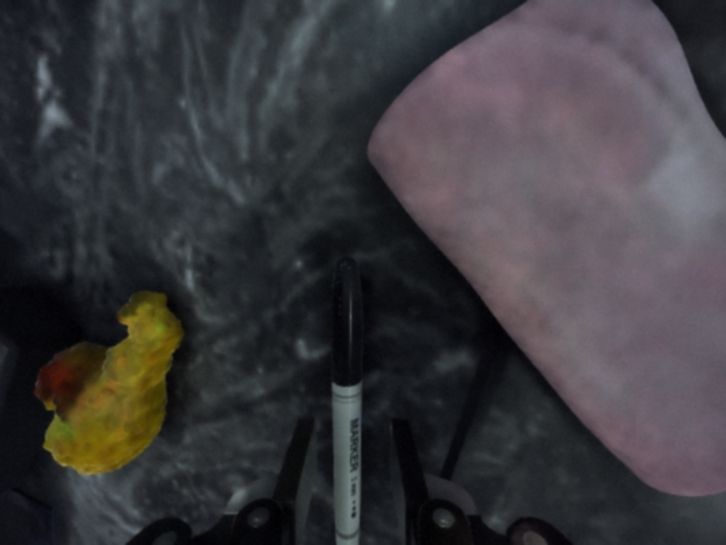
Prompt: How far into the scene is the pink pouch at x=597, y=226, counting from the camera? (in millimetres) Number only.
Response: 83

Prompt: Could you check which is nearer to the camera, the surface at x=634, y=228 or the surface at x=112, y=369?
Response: surface at x=634, y=228

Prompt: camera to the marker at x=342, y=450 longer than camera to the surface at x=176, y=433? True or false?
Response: false

